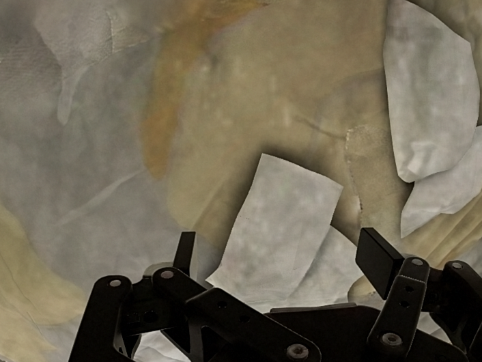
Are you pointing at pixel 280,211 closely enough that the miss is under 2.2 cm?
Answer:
yes
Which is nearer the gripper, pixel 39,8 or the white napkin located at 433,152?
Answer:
the white napkin located at 433,152
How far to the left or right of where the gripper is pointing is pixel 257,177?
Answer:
0.5 cm to the left
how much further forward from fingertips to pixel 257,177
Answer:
4.9 cm
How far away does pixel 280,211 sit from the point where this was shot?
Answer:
20.8 cm
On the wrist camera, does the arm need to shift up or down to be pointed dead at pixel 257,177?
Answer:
up
